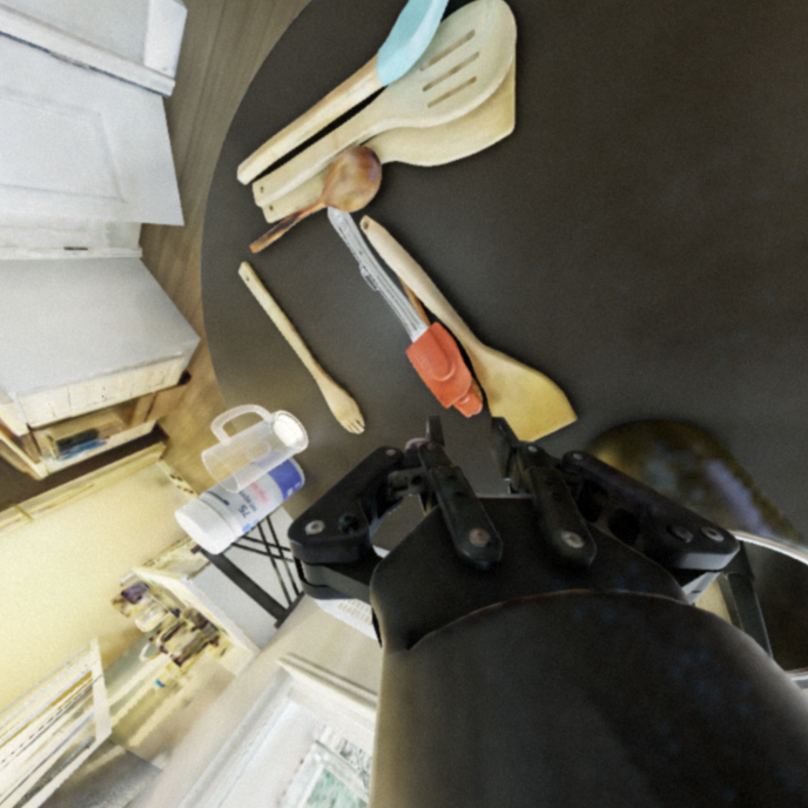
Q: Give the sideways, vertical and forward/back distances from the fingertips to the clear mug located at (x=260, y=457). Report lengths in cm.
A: Left by 30.0 cm, down by 17.7 cm, forward by 24.9 cm.
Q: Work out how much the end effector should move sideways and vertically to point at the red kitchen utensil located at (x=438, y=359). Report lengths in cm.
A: Left by 0.6 cm, up by 0.7 cm.
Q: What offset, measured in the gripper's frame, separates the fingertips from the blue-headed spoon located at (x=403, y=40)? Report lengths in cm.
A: Left by 3.9 cm, up by 24.0 cm, forward by 16.9 cm.
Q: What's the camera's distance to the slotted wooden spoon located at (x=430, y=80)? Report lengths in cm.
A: Around 22.0 cm.
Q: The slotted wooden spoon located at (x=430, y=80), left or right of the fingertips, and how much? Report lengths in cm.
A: Left by 1.9 cm.
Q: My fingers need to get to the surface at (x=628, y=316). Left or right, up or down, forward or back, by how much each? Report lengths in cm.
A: Right by 15.8 cm, up by 5.6 cm, forward by 11.2 cm.
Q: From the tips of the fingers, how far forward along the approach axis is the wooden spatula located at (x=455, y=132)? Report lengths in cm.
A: Around 17.2 cm.
